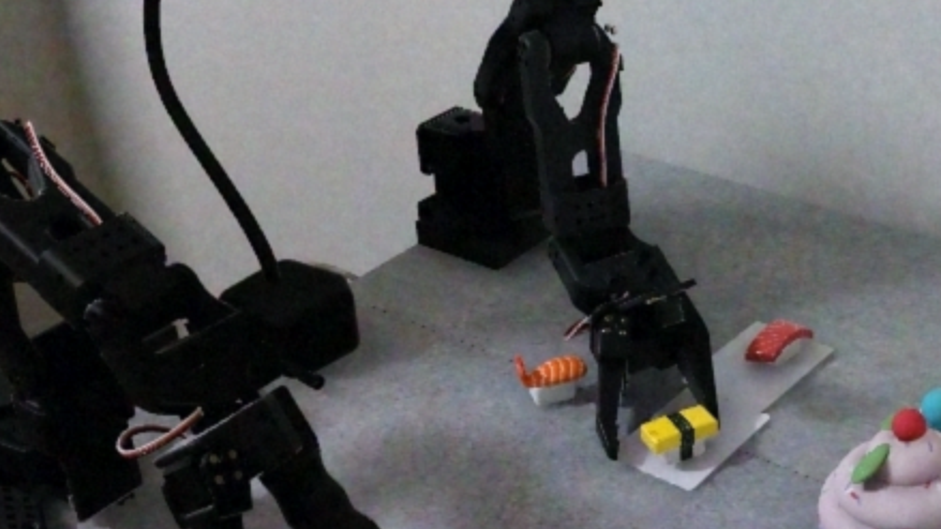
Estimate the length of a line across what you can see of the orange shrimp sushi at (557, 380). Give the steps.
Actual span ~ 3.6 cm
Opposite edges: (520, 380), (578, 380)
Span in pixels = 578 - 520 = 58 px
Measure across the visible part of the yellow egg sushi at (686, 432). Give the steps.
Actual span ~ 4.3 cm
Opposite edges: (649, 447), (715, 421)
Span in pixels = sqrt((715 - 649)**2 + (447 - 421)**2) = 71 px
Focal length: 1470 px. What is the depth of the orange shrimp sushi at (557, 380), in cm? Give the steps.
Depth = focal length * actual span / span in pixels = 1470 * 3.6 / 58 = 91.2 cm
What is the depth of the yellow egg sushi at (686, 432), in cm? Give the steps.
Depth = focal length * actual span / span in pixels = 1470 * 4.3 / 71 = 89.0 cm
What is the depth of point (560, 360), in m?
0.93
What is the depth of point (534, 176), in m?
1.05
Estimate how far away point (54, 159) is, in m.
0.75
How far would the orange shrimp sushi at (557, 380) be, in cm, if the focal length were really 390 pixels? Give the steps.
Depth = focal length * actual span / span in pixels = 390 * 3.6 / 58 = 24.2 cm
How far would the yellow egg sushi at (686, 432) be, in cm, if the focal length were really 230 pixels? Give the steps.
Depth = focal length * actual span / span in pixels = 230 * 4.3 / 71 = 13.9 cm
